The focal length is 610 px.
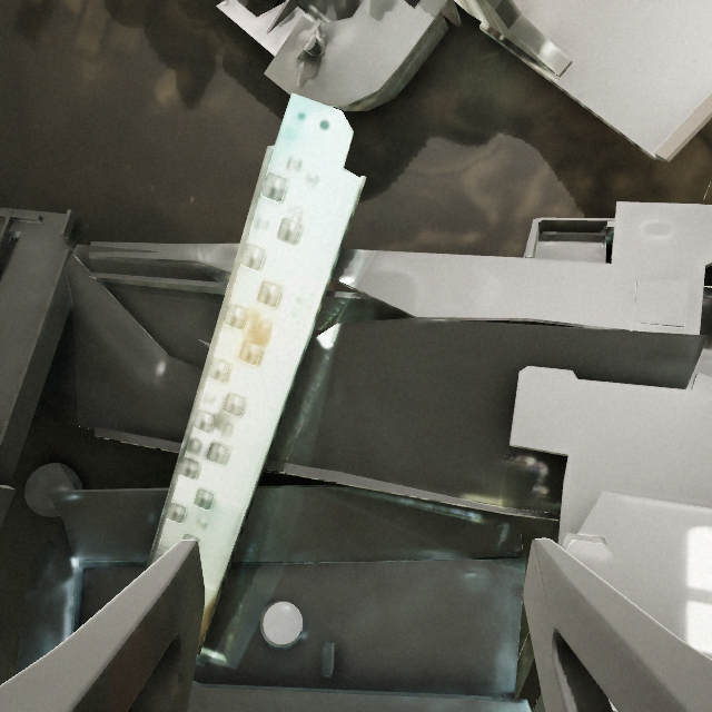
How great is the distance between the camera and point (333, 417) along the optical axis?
255mm

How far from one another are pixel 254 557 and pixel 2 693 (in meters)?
0.254

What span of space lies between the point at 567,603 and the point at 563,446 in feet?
0.389

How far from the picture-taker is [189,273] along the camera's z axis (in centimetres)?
26.2

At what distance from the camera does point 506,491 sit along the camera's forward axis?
239 millimetres

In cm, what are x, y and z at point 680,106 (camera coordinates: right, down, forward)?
(12.1, -9.4, 22.7)

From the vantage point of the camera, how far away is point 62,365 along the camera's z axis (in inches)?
11.94

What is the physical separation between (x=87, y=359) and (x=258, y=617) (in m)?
0.156

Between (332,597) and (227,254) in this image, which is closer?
(227,254)

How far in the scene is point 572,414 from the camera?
202 mm

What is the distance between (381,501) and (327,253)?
0.120m

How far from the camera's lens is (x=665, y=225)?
0.661ft

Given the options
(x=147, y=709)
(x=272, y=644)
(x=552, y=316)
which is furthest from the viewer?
(x=272, y=644)

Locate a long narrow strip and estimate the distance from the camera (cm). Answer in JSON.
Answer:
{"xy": [236, 455], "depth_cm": 26.0}

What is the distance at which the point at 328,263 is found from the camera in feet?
0.749

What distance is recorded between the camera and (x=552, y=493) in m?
0.232

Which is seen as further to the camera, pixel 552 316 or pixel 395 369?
pixel 395 369

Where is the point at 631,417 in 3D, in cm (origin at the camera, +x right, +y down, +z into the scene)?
(8.9, 2.0, 19.6)
